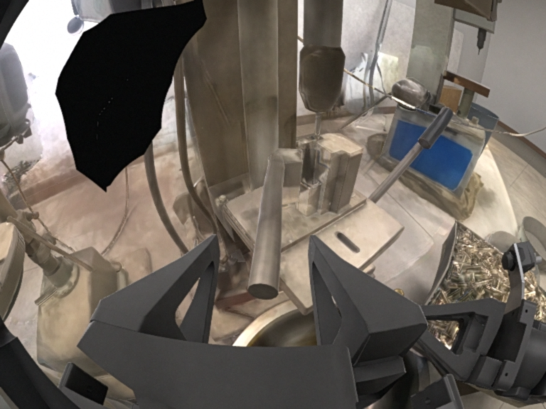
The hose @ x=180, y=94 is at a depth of 212mm.
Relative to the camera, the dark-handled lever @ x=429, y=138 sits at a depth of 281mm.
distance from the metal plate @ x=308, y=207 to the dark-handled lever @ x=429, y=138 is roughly 214mm
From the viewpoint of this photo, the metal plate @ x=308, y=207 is 253mm away.
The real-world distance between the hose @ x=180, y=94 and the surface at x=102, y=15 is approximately 138mm.
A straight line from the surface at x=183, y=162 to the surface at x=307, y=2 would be 227mm long.
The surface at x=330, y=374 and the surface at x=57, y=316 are 696mm apart.
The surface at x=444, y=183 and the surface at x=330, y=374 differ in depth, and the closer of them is the surface at x=330, y=374.
